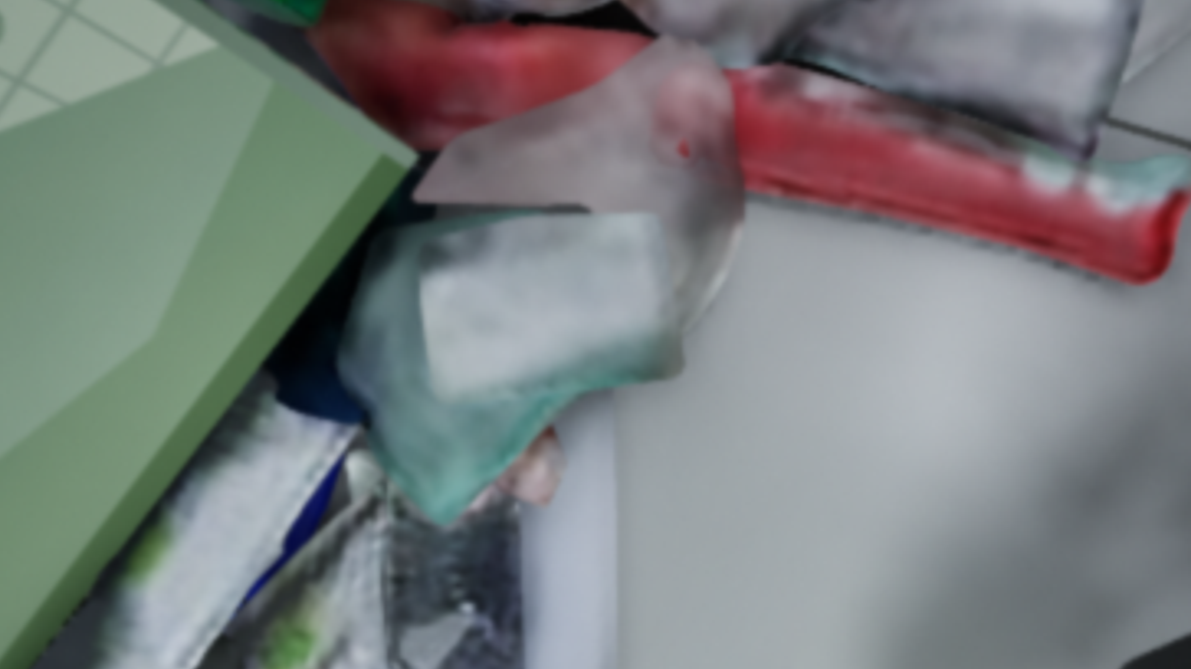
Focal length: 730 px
**Question:** Roughly how long would you say the teal packet at (579, 286) is? Answer in a sentence.
**Answer:** It comes to about 11.9 centimeters.

**Question:** Looking at the teal packet at (579, 286), how wide is it? Answer in a sentence.
**Answer:** I'd say 7.4 centimeters.

